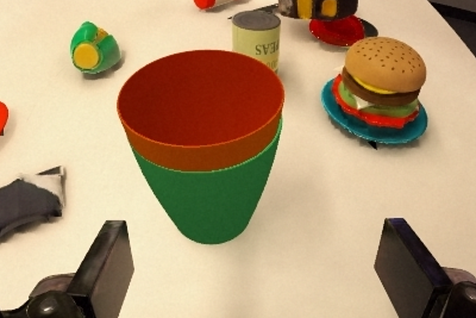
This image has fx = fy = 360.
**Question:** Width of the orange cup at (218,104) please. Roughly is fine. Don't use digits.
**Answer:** seven centimetres

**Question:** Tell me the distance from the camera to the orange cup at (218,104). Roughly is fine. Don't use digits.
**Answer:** twenty-one centimetres

